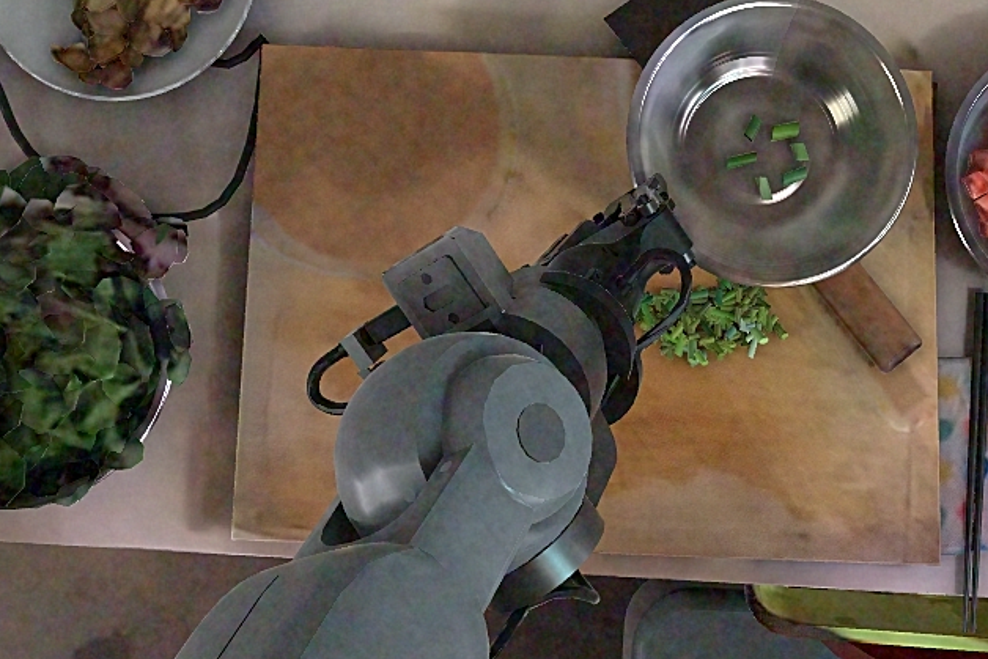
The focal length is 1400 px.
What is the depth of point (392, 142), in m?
0.885
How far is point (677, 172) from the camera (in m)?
0.831
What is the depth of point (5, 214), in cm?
82.1
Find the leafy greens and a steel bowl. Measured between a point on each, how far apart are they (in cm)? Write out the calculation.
Leafy greens: at (22, 246), depth: about 82.0 cm
Steel bowl: at (677, 90), depth: about 82.2 cm
Gap in the image plane: about 39.5 cm
Depth gap = 82.2 - 82.0 = 0.2 cm
Total distance = sqrt(gap in the image plane^2 + depth gap^2) = sqrt(39.5^2 + 0.2^2) = 39.5 cm
